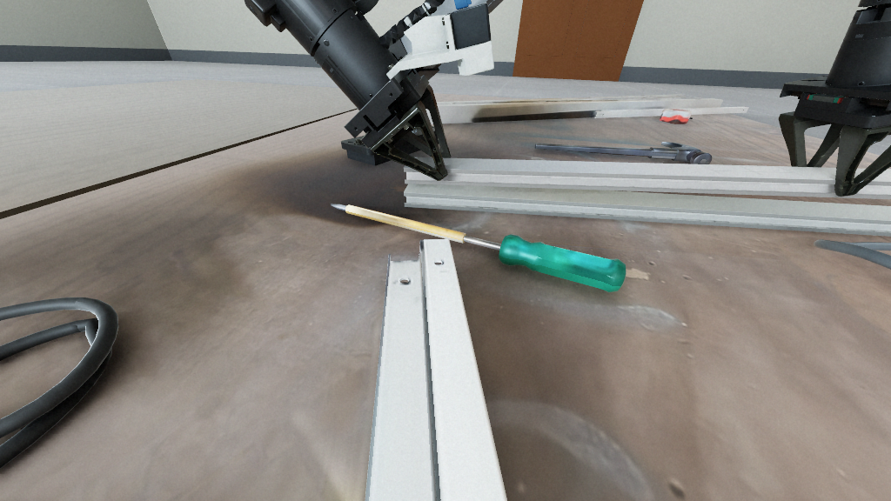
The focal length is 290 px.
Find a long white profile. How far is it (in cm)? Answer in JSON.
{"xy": [407, 379], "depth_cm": 11.0}
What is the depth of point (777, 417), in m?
0.146
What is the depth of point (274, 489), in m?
0.116
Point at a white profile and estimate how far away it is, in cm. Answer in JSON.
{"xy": [695, 183], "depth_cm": 30.2}
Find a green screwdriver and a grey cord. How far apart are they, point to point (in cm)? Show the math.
Green screwdriver: at (574, 271), depth: about 21.4 cm
Grey cord: at (857, 250), depth: about 21.3 cm
Gap across the image: about 21.0 cm
Depth gap = 21.4 - 21.3 = 0.1 cm
Distance = sqrt(gap across the image^2 + depth gap^2) = sqrt(21.0^2 + 0.1^2) = 21.0 cm
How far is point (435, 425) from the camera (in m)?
0.097
